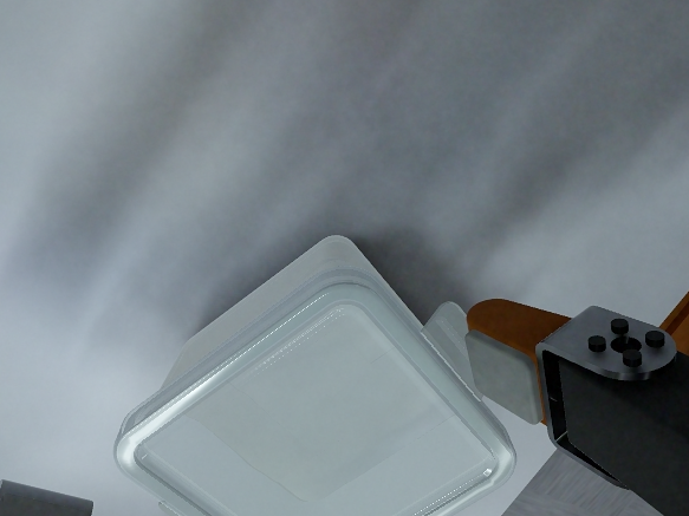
The square white kitchenware located at (305, 465) is at a depth of 16.8 cm.
The estimated depth of the spot at pixel (657, 359) from the camera is 11.0 cm.
The depth of the spot at pixel (576, 340) is 12.2 cm.
Looking through the camera, the spot at pixel (513, 381) is about 13.8 cm away.
Checking the spot at pixel (558, 509) against the spot at pixel (617, 335), the farther from the camera turns out to be the spot at pixel (558, 509).
